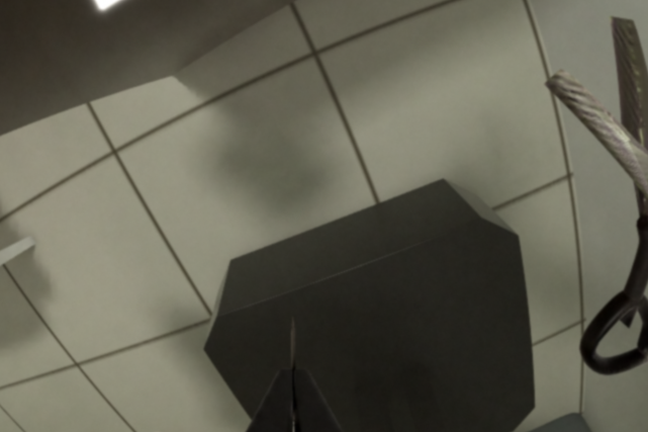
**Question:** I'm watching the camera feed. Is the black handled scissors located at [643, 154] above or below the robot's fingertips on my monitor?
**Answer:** The black handled scissors located at [643, 154] appears above the robot's fingertips in the photo.

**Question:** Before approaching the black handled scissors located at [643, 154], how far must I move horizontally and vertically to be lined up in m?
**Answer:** The move is 0.116 meters right and 0.058 meters up.

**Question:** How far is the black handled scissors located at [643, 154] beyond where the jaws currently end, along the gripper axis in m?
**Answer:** About 0.033 meters along the axis.

